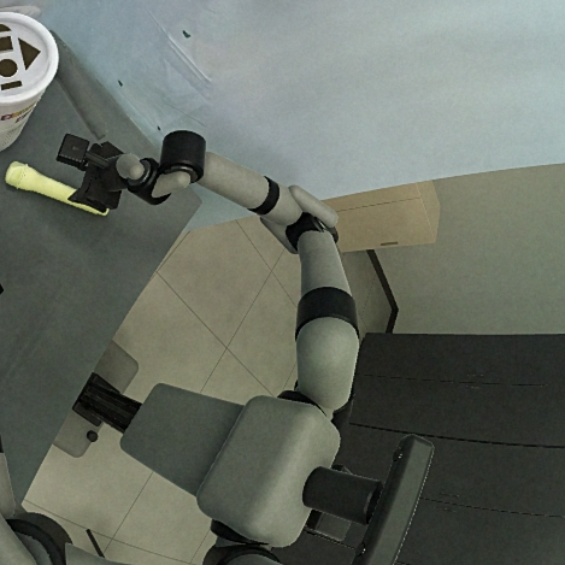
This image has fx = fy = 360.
Please determine whether the point at (186, 255) is closer to the camera than the point at (271, 186).
nope
Please determine whether the point at (230, 463) is closer to the camera than the point at (13, 555).
nope
Please determine whether the point at (228, 255) is closer to the camera than the point at (169, 370).
nope
Compute the depth of the point at (222, 301) in camera coordinates. (in metres)
around 1.95 m
How far is the point at (230, 463) from the point at (169, 370)? (in metres)
around 1.32 m
